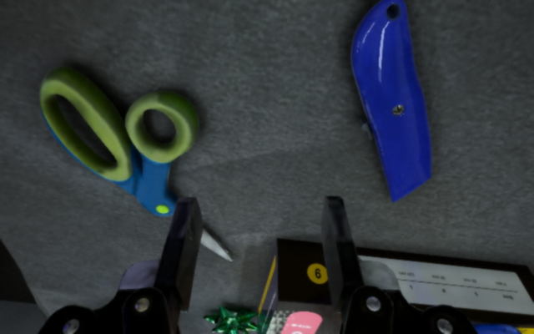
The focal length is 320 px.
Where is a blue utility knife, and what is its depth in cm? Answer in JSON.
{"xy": [375, 80], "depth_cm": 16.1}
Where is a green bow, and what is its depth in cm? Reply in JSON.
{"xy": [235, 318], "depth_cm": 35.1}
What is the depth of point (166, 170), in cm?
21.2
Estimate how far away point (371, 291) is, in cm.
9.4
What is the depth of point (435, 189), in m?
0.23
